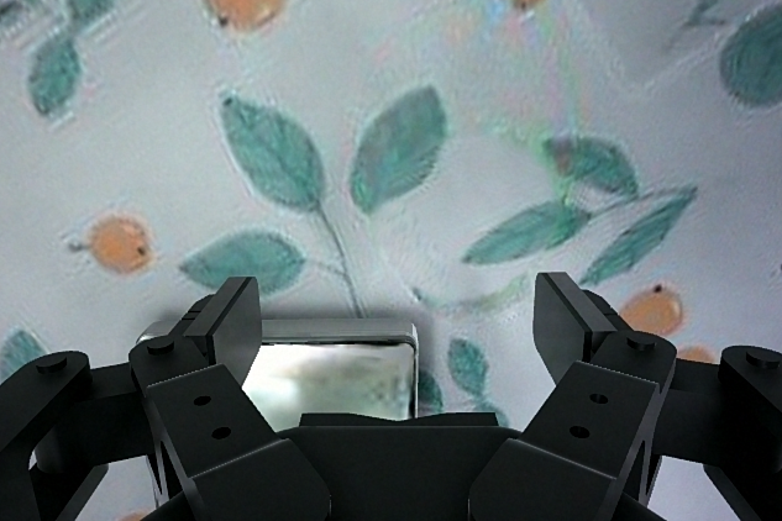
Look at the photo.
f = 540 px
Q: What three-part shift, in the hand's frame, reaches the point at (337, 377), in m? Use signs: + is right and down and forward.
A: [-0.019, +0.039, +0.024]
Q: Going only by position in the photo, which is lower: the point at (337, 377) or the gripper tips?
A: the point at (337, 377)
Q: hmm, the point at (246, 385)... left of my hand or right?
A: left
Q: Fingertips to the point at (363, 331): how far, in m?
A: 0.040
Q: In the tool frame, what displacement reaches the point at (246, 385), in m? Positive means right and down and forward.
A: [-0.052, +0.043, +0.024]
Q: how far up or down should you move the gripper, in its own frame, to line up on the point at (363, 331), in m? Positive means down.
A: +0.024
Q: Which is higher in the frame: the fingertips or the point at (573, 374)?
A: the fingertips
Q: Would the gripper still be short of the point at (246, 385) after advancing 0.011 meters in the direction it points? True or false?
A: true
